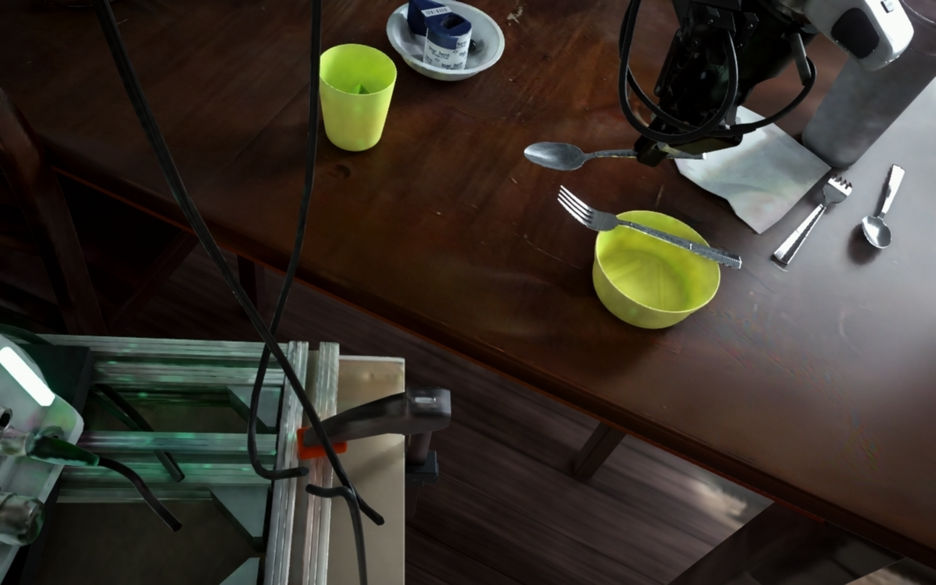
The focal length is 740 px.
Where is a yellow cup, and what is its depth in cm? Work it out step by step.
Position in the image: (362, 123)
Edges: (357, 44), (357, 151)
Apparent size = 151 − 44 = 107 px
Actual size ≈ 10.4 cm
Depth = focal length × actual size / apparent size = 740 × 10.4 / 107 = 71.9 cm
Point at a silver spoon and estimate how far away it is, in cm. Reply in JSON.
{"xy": [562, 159], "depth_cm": 67.3}
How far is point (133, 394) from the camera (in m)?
0.54
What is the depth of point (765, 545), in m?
0.80
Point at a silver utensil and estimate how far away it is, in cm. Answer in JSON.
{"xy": [785, 249], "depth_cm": 78.1}
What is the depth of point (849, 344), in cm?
72.5
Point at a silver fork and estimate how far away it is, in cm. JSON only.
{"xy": [730, 260], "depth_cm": 69.1}
